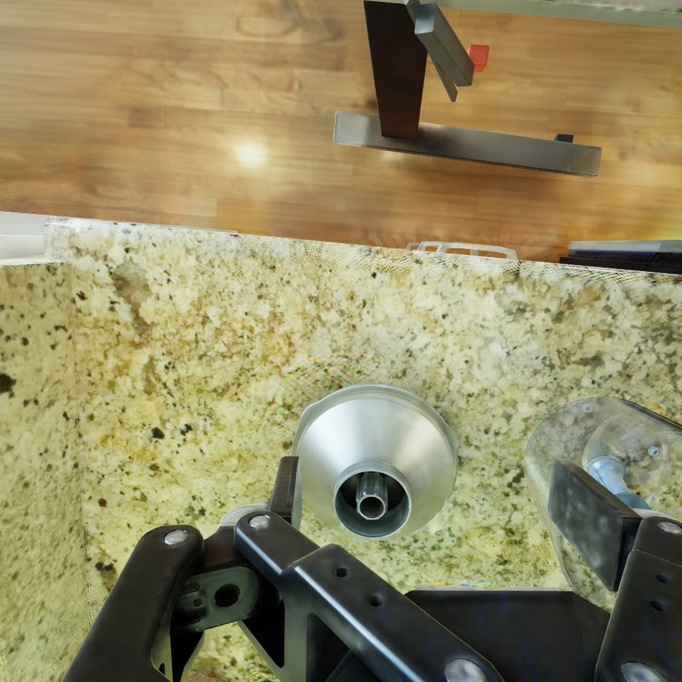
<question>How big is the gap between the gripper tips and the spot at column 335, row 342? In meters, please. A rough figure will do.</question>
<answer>Roughly 0.21 meters.</answer>
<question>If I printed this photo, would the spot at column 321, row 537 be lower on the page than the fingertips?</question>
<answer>Yes.</answer>
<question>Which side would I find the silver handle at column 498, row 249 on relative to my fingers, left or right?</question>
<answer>Right, judging by the image.</answer>
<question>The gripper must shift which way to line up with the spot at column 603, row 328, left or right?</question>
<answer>Right, as far as I can tell.</answer>
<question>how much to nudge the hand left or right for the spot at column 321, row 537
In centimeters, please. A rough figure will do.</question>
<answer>It's 5 centimeters left.</answer>
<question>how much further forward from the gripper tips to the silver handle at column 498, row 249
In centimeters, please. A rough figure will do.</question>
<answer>Still 29 centimeters.</answer>
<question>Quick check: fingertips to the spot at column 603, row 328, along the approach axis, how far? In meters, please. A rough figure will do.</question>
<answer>Approximately 0.19 meters.</answer>
